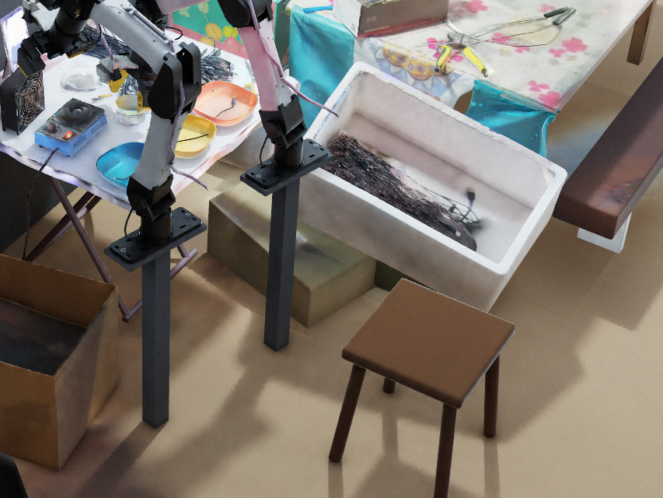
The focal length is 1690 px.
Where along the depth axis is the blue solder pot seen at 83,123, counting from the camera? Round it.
3.7 metres

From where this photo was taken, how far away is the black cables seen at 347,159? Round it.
4.0 metres

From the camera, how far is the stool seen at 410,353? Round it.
3.5 metres

